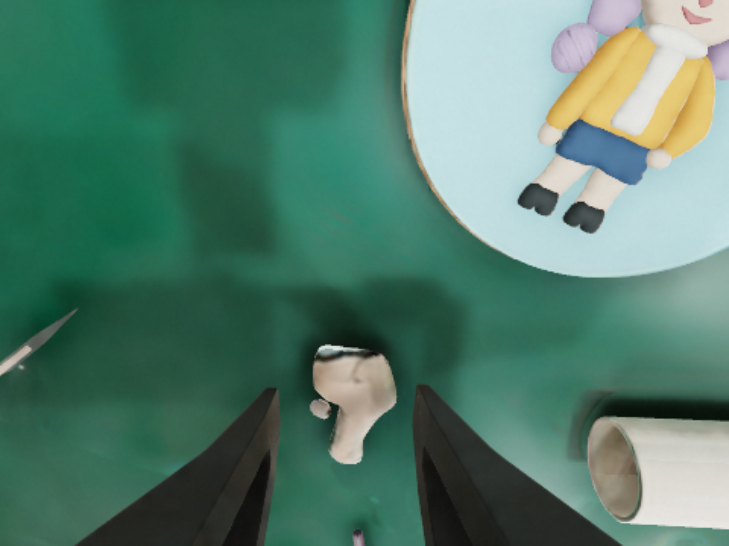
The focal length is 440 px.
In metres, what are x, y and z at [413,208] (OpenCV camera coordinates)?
(0.012, -0.016, 0.106)

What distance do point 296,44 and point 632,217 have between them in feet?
0.270

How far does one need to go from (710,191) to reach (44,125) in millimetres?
150

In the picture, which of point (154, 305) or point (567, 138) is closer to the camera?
point (567, 138)

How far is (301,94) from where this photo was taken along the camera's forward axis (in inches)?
3.79

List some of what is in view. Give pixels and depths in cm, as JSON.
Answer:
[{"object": "white rolling pipe", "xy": [653, 451], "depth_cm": 10.8}]

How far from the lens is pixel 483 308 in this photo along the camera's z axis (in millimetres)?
116

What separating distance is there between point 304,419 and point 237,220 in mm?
63

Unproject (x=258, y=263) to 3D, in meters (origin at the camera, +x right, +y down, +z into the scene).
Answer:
(-0.028, -0.003, 0.112)

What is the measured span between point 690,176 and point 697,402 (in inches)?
2.66

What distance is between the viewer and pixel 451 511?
0.307 ft

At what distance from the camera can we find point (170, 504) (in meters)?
0.061

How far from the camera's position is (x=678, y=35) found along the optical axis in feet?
0.273

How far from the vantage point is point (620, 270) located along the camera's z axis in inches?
4.11

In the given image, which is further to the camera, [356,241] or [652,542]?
[652,542]

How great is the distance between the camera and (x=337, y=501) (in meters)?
0.143

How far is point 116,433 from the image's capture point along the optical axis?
0.438 feet

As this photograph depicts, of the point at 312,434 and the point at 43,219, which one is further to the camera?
the point at 312,434
